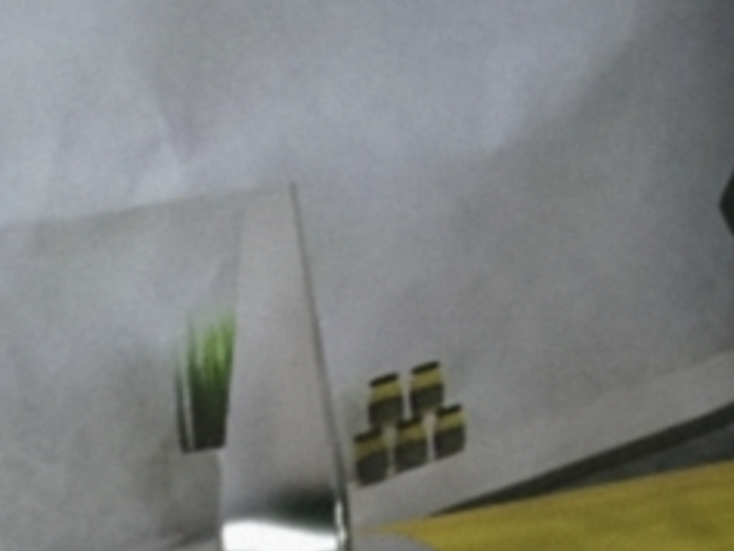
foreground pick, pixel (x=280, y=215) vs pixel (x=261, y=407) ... pixel (x=261, y=407)
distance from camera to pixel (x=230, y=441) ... 13.4 cm
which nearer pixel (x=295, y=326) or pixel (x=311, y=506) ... pixel (x=311, y=506)
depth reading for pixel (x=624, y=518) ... 50.5 cm
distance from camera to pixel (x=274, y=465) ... 12.3 cm
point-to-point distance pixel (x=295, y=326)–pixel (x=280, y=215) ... 9.4 cm
